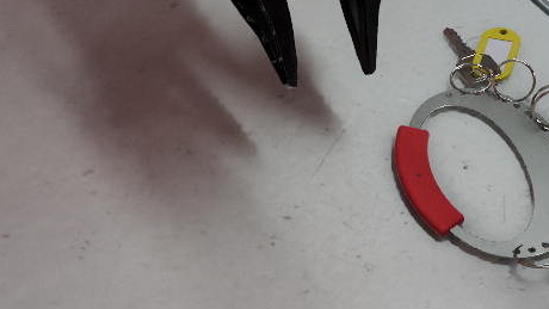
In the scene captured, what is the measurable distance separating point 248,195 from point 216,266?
0.054 m

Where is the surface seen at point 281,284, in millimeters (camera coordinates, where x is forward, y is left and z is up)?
(881, -3, -65)

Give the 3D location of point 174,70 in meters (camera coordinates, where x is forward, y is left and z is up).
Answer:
(1.007, 0.057, 0.048)

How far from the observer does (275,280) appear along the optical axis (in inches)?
34.76

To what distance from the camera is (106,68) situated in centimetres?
101.0

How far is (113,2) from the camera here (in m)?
1.056

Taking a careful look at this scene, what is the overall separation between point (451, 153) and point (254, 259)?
0.429 ft

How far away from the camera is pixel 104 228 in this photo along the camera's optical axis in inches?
35.98

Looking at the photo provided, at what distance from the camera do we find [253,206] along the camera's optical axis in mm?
923

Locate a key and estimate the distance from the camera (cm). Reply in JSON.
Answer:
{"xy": [493, 53], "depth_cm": 100.7}

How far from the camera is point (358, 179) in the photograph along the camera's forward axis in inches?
36.86

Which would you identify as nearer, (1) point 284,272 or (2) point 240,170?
(1) point 284,272

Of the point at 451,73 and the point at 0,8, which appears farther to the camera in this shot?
the point at 0,8

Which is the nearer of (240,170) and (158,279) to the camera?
(158,279)

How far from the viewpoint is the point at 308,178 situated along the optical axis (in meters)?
0.938

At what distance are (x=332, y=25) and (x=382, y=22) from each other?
3.0 cm

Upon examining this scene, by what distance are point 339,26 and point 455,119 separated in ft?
0.343

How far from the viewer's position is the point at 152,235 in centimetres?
90.9
